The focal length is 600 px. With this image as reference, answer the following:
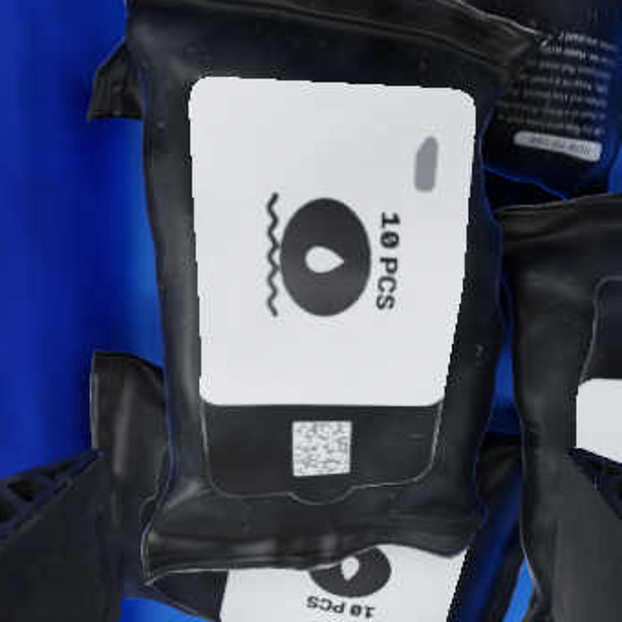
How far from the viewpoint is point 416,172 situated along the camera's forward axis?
0.374 feet

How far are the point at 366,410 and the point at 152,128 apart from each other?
72mm

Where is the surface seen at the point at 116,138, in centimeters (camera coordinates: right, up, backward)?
(-5.1, 4.6, -16.9)

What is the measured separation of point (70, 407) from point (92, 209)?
2.09 inches

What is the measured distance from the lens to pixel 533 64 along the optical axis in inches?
4.92

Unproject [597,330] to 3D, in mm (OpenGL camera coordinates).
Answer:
(65, -4, -130)

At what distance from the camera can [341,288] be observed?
0.394 ft

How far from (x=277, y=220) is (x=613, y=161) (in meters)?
0.09

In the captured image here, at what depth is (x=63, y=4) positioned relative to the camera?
0.479ft

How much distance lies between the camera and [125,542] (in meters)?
0.18

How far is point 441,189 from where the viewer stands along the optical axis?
114 mm

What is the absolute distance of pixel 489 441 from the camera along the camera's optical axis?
161 millimetres

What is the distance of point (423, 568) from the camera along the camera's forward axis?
0.532 feet

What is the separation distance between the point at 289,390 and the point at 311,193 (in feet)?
0.14
